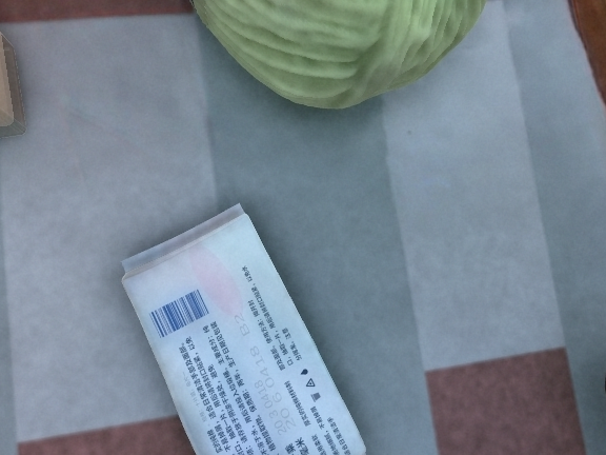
Estimate how far from the lens the white tissue pack near (248, 378) is.
0.138 m
Q: distance between the white tissue pack near (248, 378) and the spot at (253, 433)?
0.015 m
Depth to the spot at (187, 289), please.
0.138 m
How far is the spot at (196, 372) from me, looking through this camera?
0.136 m
Please tell me the depth of the spot at (261, 314) as seen from the camera.
0.141 m
Report the depth value at the spot at (253, 433).
0.136 m
does the spot at (197, 311) sit further than 0.07 m away from the lens
Yes
